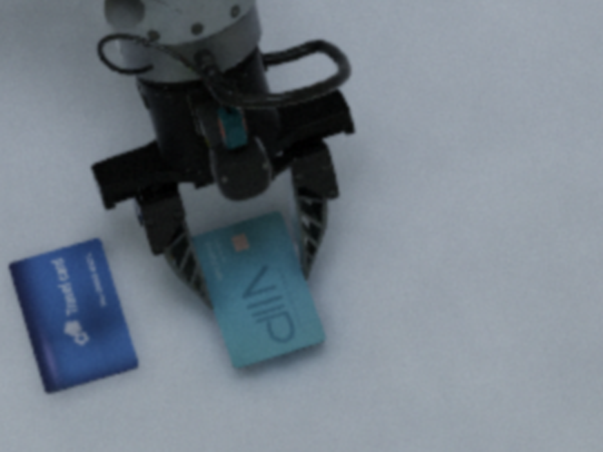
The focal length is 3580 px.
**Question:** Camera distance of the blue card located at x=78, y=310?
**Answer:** 2.01 metres

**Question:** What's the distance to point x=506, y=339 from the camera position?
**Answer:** 1.99 metres

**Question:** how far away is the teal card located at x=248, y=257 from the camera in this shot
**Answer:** 2.00 metres

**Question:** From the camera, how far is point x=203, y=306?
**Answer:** 2.01 metres

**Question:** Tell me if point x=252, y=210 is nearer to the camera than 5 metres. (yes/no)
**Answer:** yes

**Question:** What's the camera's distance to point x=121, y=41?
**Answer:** 1.88 metres

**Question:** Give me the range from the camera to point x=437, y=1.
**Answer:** 2.10 metres

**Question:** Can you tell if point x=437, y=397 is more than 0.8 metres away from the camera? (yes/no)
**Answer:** yes

